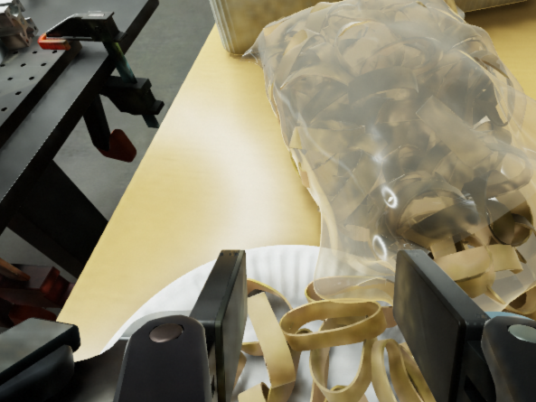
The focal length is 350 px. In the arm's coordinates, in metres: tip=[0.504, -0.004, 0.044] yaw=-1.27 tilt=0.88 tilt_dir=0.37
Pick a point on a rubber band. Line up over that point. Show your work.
Rubber band: at (352, 390)
Spot straight below the gripper: (322, 358)
Error right in the picture: about 0.012 m
Error up in the picture: about -0.017 m
Picture right, in the arm's axes = (cos(yaw), sin(yaw)) = (cos(-1.27), sin(-1.27)) = (0.296, -0.955)
Picture up, in the arm's axes = (-sin(yaw), cos(yaw)) = (0.955, 0.296)
Move = error right * picture right + error up * picture up = 0.012 * (0.296, -0.955) + (-0.017) * (0.955, 0.296) = (-0.013, -0.016) m
Goal = tip + move = (0.504, -0.004) + (-0.013, -0.016) = (0.491, -0.020) m
Distance to move = sqrt((-0.013)^2 + (-0.016)^2) = 0.021 m
Already lined up (within 0.02 m)? 0.021 >= 0.02, so no
